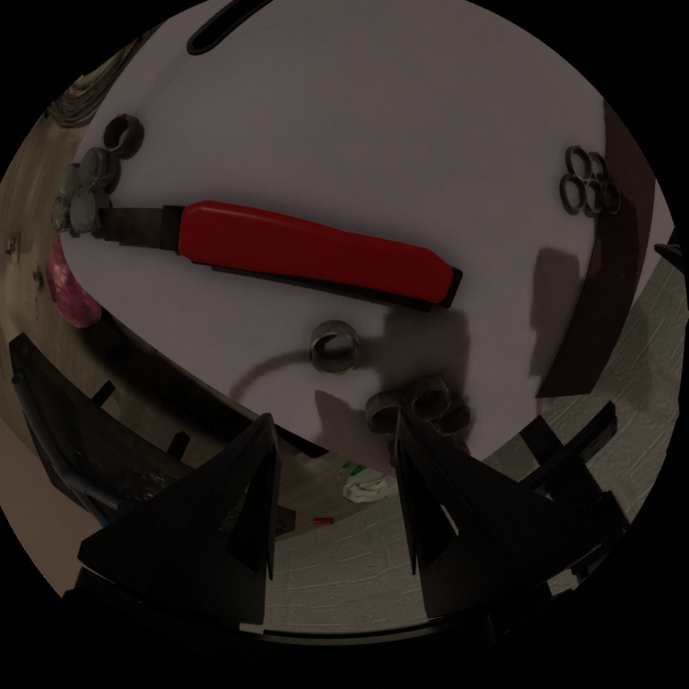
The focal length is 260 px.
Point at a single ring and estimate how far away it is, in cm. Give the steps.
Position in the image: (346, 363)
Edge pixels: (334, 320), (334, 375)
Size in the image = 375 - 320 = 55 px
True size ≈ 2.8 cm
Depth = focal length * true size / size in the image = 260 * 2.8 / 55 = 13.2 cm
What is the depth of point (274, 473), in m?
0.085
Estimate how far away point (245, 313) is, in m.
0.128
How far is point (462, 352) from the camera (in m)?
0.148
